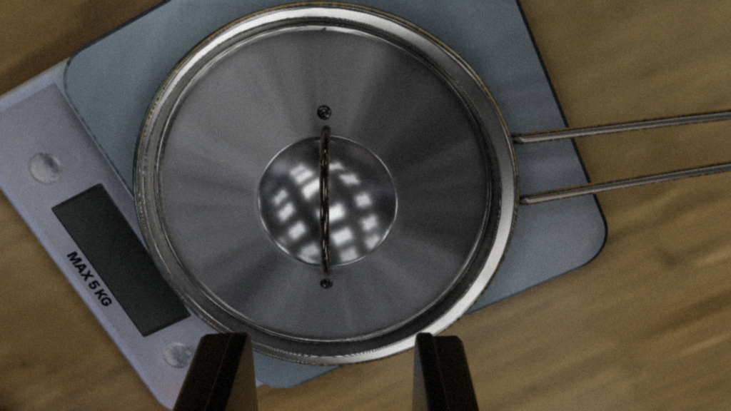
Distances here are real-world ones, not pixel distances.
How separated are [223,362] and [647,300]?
23.0cm

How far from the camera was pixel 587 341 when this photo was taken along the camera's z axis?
0.273 metres

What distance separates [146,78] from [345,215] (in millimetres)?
82

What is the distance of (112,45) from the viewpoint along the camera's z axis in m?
0.204

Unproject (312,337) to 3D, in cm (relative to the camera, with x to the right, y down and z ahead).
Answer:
(-1.9, 4.7, 21.7)

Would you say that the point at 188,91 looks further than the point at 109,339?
No

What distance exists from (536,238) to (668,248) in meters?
0.071

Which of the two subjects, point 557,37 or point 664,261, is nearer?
point 557,37

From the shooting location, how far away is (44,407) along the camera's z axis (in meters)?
0.291

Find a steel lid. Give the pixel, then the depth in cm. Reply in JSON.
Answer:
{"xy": [317, 183], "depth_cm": 19.9}

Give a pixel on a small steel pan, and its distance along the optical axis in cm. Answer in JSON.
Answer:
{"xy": [535, 139], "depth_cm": 18.8}

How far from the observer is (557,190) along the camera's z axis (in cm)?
19.4

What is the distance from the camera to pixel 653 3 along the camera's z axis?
0.731 feet

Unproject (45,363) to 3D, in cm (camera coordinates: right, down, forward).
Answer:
(-14.7, 7.2, 28.2)

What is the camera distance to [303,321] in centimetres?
21.4

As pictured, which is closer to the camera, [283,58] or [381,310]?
[283,58]

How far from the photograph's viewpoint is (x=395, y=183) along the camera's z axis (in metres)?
0.190

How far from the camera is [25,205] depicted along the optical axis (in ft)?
0.775

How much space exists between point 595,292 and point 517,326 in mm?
36
